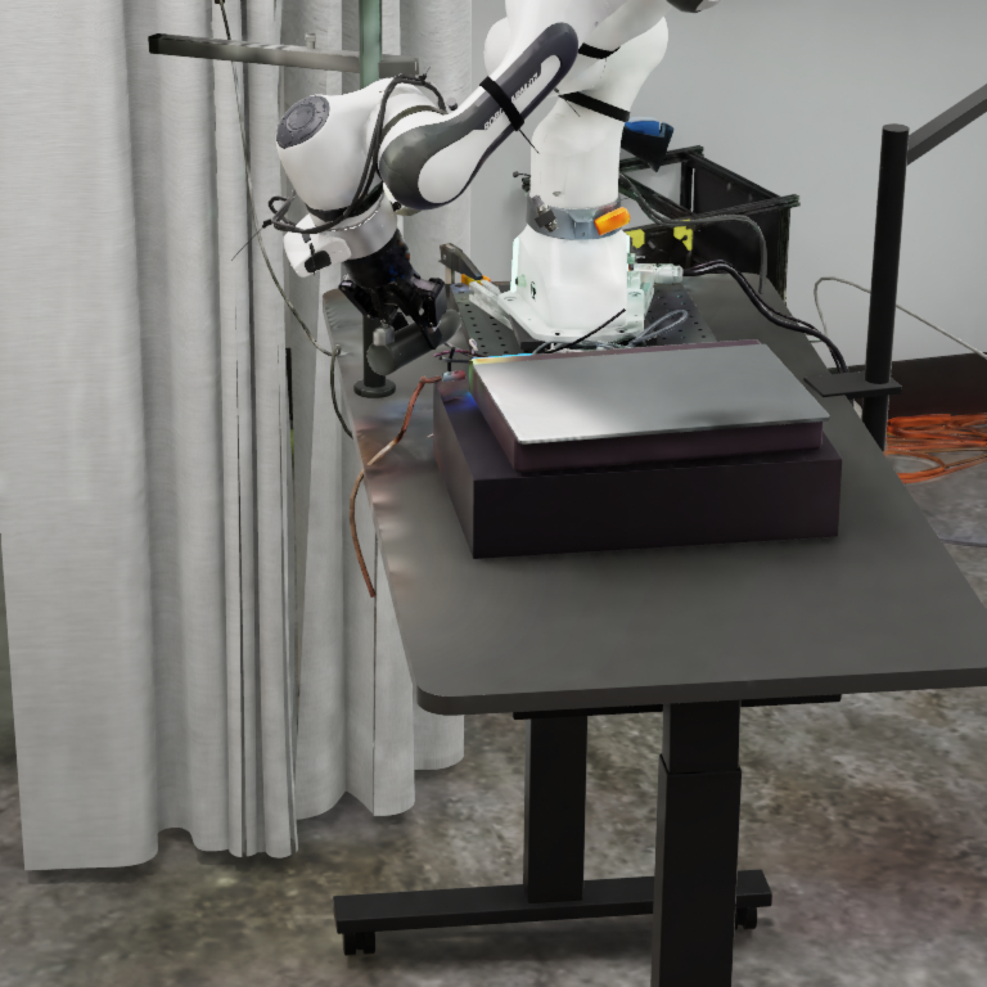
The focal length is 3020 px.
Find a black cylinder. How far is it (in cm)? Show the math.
Pixel: (405, 342)
Edges: (382, 325), (404, 365)
Size in the image = √((404 - 382)² + (365 - 325)²) = 46 px
Physical size ≈ 5.4 cm
Depth = focal length · physical size / size in the image = 3020 · 5.4 / 46 = 354.5 cm
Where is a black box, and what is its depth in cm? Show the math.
Pixel: (589, 518)
Edges: (439, 467), (841, 467)
Size in the image = 841 - 439 = 402 px
Physical size ≈ 44.4 cm
Depth = focal length · physical size / size in the image = 3020 · 44.4 / 402 = 333.6 cm
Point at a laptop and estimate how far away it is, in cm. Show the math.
Pixel: (681, 401)
Edges: (483, 416), (808, 391)
Size in the image = √((808 - 483)² + (416 - 391)²) = 326 px
Physical size ≈ 35.4 cm
Depth = focal length · physical size / size in the image = 3020 · 35.4 / 326 = 327.9 cm
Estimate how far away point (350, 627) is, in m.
4.55
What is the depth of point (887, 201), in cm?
359.5
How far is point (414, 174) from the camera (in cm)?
323.6
